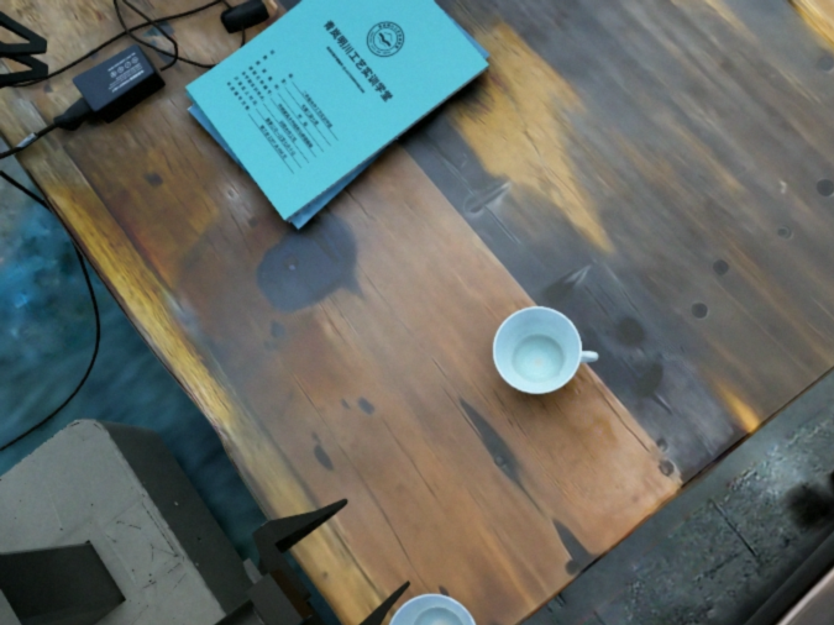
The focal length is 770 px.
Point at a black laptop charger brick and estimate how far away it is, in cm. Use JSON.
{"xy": [110, 79], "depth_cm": 91.7}
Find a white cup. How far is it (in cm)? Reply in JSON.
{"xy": [546, 348], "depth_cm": 83.2}
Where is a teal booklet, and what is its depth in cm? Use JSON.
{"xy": [286, 103], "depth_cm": 89.6}
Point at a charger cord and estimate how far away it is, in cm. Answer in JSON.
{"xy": [245, 15], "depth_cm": 93.3}
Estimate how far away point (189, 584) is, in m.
1.27
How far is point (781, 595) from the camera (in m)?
1.11
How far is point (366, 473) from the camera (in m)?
0.83
